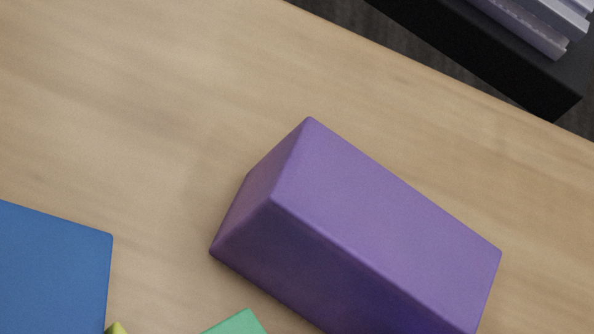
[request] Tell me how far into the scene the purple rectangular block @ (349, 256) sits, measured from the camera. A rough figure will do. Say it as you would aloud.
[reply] Twenty inches.
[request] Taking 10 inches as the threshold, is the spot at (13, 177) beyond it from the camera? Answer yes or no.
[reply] Yes.
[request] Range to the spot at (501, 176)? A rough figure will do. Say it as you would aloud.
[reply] Twenty-four inches.
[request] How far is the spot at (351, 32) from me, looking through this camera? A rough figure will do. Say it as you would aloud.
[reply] Twenty-four inches.
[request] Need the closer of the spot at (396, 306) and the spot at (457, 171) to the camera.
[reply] The spot at (396, 306).
